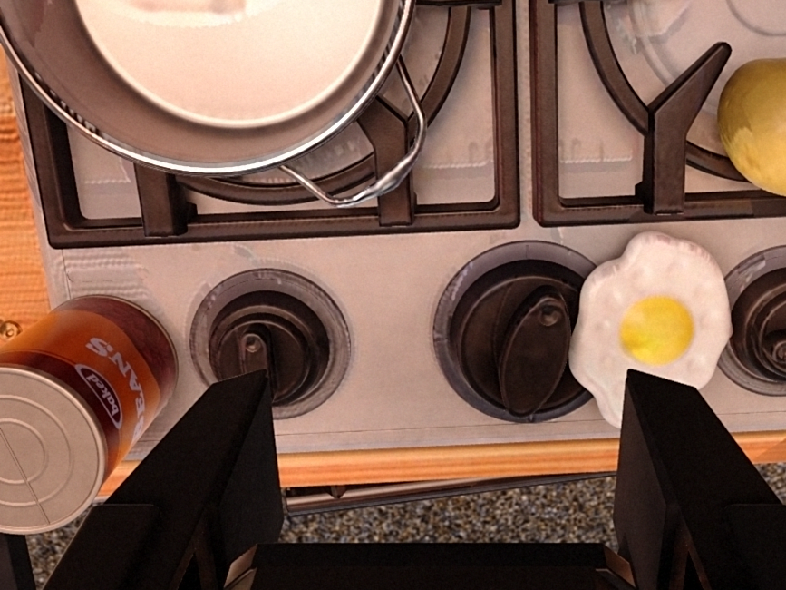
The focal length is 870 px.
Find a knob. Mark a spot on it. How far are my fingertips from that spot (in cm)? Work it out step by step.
Where the fingertips would meet: pixel (448, 448), depth ≈ 13.8 cm
Knob: pixel (520, 316), depth ≈ 24.4 cm
Forward = object depth − fingertip depth = 24.4 − 13.8 = 10.6 cm
Right of the fingertips ≈ 1.9 cm
Down from the fingertips ≈ -1.8 cm
Straight-line distance = √(forward² + right² + down²) = √(10.6² + 1.9² + (-1.8)²) = 10.9 cm
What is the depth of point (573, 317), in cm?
25.4
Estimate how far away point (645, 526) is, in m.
0.115
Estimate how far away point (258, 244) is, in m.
0.258
